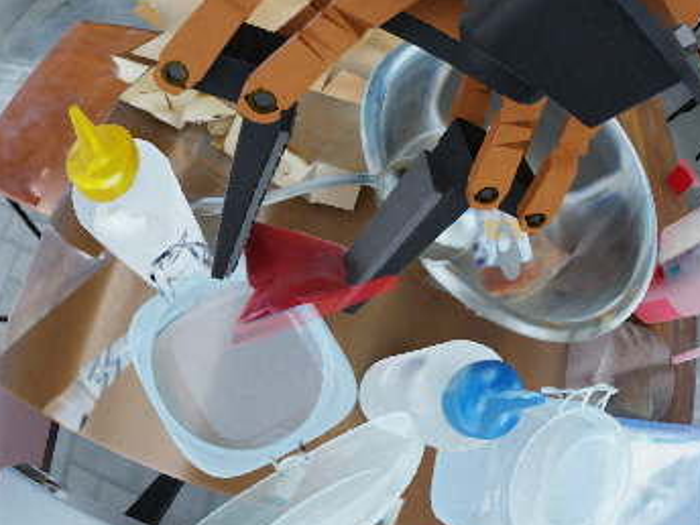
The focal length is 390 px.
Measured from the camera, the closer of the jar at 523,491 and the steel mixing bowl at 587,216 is the jar.
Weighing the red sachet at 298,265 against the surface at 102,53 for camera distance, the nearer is the red sachet at 298,265.
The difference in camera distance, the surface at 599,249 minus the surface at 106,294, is 3.9 cm.
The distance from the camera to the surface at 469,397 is 14.1 cm.
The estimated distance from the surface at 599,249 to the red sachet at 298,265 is 28.8 cm.
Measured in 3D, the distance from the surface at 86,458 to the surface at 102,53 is 86.6 cm.
